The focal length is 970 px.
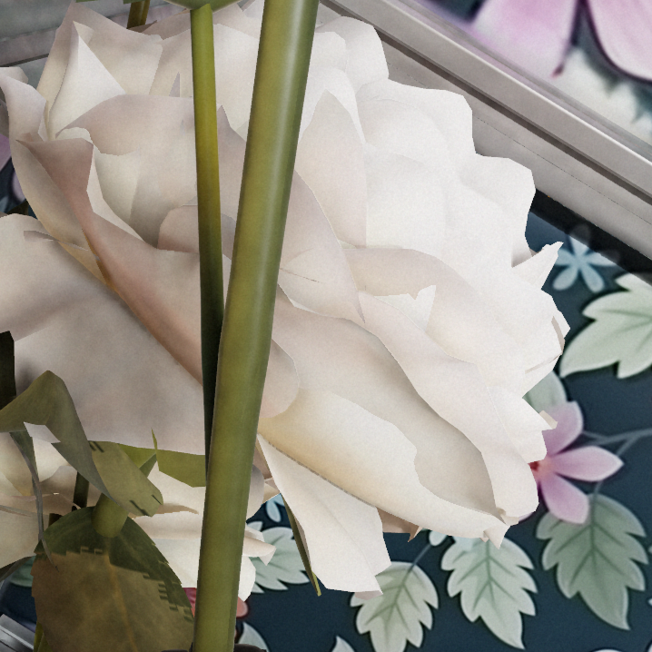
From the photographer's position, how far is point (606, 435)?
442 millimetres

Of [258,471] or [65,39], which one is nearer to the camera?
[65,39]

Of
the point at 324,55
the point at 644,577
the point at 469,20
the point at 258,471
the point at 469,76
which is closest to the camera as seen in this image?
the point at 324,55

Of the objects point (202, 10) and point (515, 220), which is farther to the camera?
point (515, 220)

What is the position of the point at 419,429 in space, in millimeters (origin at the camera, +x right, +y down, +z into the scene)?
(9, 10, 93)

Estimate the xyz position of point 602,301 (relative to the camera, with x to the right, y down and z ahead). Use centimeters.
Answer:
(11.7, -1.0, 41.9)

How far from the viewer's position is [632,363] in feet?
1.400

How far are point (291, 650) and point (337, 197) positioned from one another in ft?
1.598

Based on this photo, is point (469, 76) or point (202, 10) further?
point (469, 76)

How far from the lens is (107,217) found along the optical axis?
8.5cm

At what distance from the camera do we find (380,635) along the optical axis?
516 millimetres

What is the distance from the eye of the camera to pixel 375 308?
88mm

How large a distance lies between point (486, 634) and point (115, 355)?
17.46 inches

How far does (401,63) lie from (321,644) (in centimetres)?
31.5

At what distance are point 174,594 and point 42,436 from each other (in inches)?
1.77

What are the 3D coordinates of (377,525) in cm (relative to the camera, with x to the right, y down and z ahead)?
(0.6, 2.5, 11.8)

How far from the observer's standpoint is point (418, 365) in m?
0.090

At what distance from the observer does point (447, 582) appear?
1.618 ft

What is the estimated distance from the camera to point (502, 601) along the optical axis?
490mm

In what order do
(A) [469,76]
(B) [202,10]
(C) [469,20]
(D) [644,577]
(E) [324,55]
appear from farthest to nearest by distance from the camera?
(D) [644,577] → (C) [469,20] → (A) [469,76] → (E) [324,55] → (B) [202,10]

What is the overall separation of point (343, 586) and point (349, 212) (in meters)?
0.038

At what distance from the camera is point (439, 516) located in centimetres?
10.5

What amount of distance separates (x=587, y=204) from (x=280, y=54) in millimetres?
325
